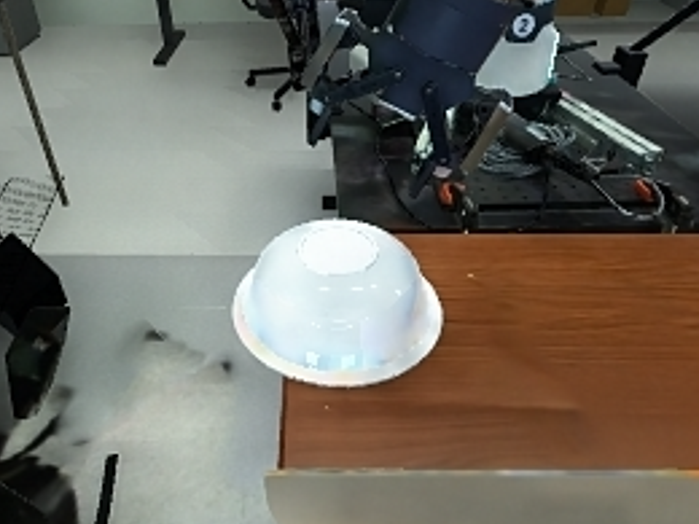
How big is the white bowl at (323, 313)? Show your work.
True span ≈ 16.6 cm
Opposite edges: (271, 244), (400, 373)
Span in pixels = √((400 − 271)² + (373 − 244)²) = 182 px
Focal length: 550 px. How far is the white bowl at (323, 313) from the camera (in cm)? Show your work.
Distance from the camera = focal length × true span ÷ span in pixels = 550 × 16.6 ÷ 182 = 50.2 cm
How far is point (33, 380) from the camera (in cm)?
126.9
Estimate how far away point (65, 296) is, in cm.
164.3
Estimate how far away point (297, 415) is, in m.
0.446
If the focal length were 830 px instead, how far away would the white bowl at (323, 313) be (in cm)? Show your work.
Distance from the camera = focal length × true span ÷ span in pixels = 830 × 16.6 ÷ 182 = 75.7 cm
